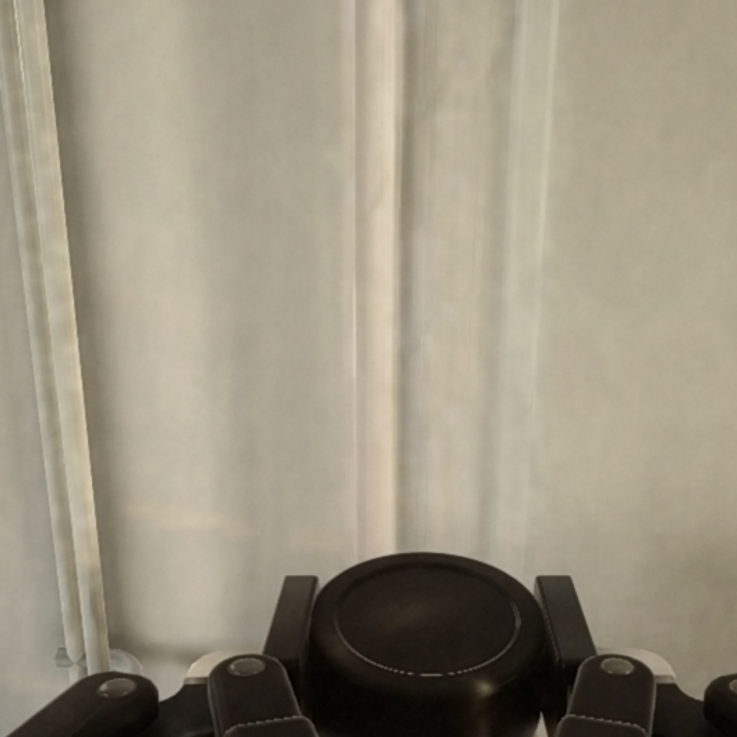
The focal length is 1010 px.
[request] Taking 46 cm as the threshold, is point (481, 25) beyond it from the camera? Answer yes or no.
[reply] No.
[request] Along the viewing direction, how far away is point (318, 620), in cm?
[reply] It's 18.3 cm away.
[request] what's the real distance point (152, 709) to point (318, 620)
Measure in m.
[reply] 0.040 m or so.
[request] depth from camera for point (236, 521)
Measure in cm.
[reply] Estimated at 24.6 cm.
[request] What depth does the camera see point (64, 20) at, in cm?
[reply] 20.8 cm from the camera.
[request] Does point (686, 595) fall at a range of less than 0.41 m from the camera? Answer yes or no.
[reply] Yes.
